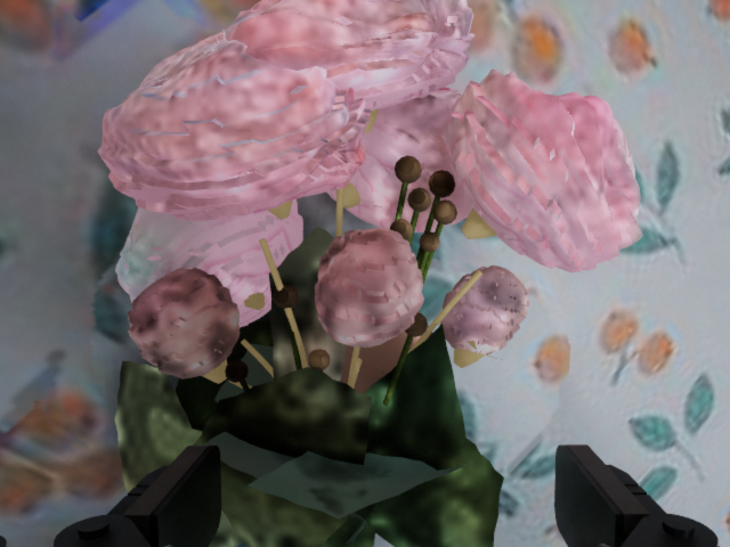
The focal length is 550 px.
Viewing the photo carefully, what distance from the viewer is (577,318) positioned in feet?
0.87

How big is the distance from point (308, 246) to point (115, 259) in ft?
0.27

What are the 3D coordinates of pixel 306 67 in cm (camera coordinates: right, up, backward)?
(-1.3, 4.5, -12.1)

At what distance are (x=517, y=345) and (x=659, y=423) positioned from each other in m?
0.11

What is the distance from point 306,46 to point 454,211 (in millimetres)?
57

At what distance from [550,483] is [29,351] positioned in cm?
24.1

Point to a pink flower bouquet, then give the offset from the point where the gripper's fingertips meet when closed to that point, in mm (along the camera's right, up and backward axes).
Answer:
[283, 411], offset (-29, 15, -6)

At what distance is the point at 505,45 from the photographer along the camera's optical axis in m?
0.23

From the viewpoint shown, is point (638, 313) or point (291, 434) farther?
point (638, 313)

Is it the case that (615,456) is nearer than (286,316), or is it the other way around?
(286,316)

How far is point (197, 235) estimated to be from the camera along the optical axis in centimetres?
16.0

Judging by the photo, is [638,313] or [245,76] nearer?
[245,76]

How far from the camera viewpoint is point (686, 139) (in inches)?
10.44

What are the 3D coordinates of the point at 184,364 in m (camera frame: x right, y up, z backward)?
(-0.049, -0.025, -0.153)

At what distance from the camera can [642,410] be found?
11.36 inches

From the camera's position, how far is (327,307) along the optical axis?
5.14 inches

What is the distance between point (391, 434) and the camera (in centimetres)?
15.7

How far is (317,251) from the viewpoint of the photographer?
0.16 meters
